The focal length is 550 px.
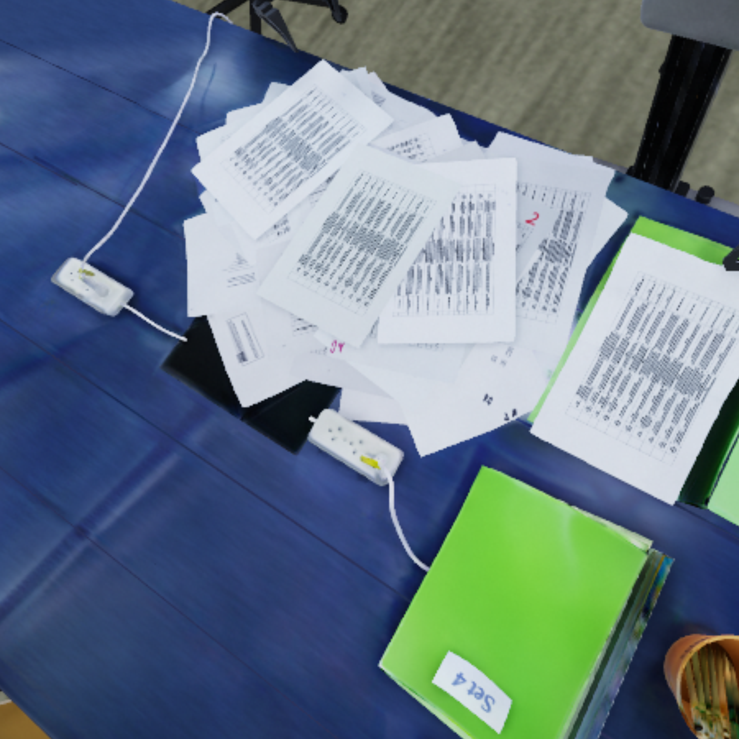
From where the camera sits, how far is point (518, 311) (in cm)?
84.0

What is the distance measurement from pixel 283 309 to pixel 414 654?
0.572 metres

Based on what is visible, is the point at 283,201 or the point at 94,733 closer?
the point at 94,733

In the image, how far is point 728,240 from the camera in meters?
0.789

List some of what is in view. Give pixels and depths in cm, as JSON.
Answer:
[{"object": "flat black rectangle", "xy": [291, 411], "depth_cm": 88.4}]

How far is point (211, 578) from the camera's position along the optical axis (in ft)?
2.732

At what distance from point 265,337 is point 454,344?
0.316 m

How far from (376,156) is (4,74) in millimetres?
905

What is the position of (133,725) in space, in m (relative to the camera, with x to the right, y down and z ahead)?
(-0.333, 0.507, 0.793)

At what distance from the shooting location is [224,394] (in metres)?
0.925

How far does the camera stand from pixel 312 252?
96.2 cm

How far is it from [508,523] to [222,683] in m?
0.465

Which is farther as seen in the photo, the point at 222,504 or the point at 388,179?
the point at 388,179

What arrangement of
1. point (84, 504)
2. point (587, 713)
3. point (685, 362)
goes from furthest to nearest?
point (84, 504) > point (685, 362) > point (587, 713)

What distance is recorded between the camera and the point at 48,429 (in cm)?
99.4

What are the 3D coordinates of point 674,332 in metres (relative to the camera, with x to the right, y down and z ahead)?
(0.428, -0.053, 0.735)

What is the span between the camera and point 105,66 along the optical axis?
1.252 meters

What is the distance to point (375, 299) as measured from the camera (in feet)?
2.954
